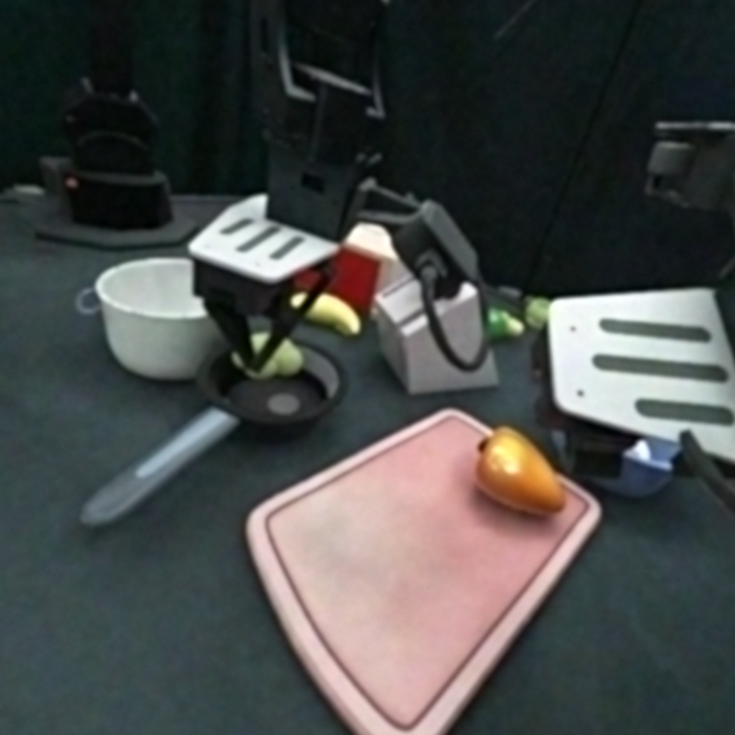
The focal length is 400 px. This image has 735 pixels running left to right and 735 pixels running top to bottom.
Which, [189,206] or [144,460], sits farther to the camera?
[189,206]

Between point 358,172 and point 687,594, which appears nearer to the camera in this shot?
point 358,172

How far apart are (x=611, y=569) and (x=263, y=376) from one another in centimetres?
27.4

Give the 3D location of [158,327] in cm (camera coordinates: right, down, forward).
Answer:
(-15.4, -3.1, 31.7)

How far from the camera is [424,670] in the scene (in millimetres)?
197

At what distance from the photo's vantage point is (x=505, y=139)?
657 mm

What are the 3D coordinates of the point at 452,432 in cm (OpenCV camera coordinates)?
(7.4, 5.4, 34.3)

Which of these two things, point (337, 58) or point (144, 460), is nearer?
point (144, 460)

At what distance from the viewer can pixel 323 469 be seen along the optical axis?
30.0 centimetres

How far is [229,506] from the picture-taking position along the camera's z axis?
26.4cm

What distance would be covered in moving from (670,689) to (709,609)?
0.075m

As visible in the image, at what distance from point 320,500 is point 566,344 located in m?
0.189

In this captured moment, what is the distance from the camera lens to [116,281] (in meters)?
0.360

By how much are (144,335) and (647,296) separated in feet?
1.067

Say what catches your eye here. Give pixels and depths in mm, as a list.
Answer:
- pink cutting board (453, 592): 230 mm
- black frying pan (290, 405): 343 mm
- orange yellow pepper (520, 485): 262 mm

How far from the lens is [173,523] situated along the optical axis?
0.819ft

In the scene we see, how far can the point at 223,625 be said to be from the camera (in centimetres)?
21.1

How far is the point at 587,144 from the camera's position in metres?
0.524
